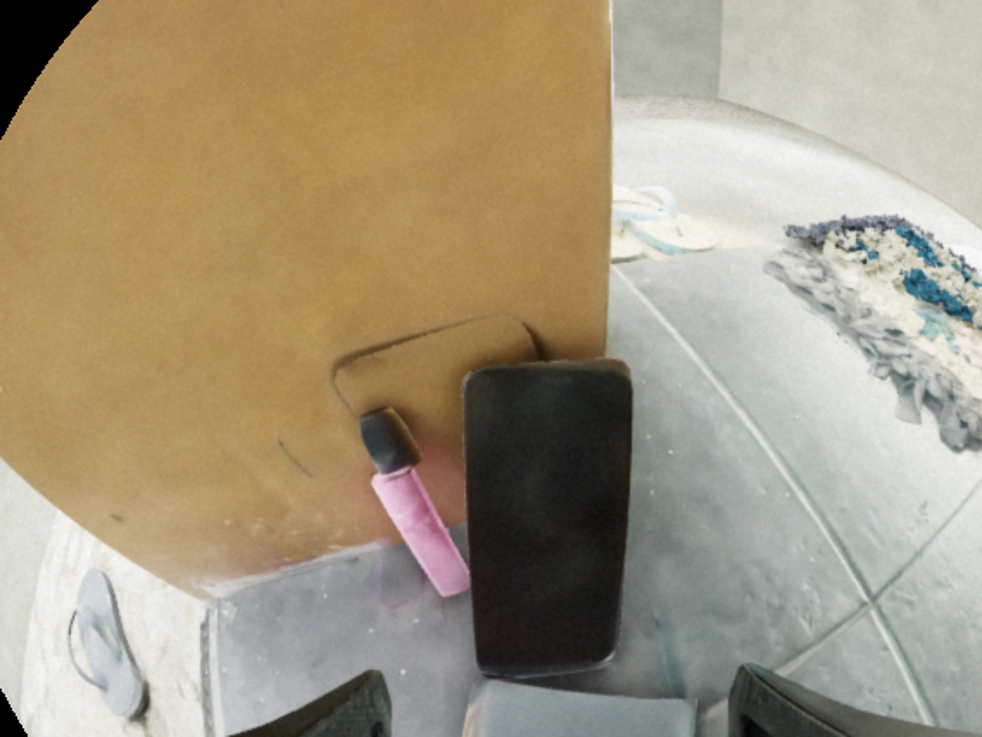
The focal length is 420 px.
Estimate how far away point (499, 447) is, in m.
0.16
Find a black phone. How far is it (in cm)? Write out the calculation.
Location: (515, 482)
Opposite edges: (466, 521), (628, 516)
Apparent size = sqrt((628 - 466)**2 + (521 - 516)**2) = 162 px
True size ~ 6.7 cm
Depth = focal length * true size / apparent size = 420 * 6.7 / 162 = 17.4 cm
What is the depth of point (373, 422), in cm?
15.3
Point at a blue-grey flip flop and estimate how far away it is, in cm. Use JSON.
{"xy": [106, 591], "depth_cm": 31.3}
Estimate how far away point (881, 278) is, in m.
0.40
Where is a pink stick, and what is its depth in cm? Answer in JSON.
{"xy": [385, 423], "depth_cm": 15.5}
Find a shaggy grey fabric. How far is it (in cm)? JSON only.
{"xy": [944, 299], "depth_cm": 35.6}
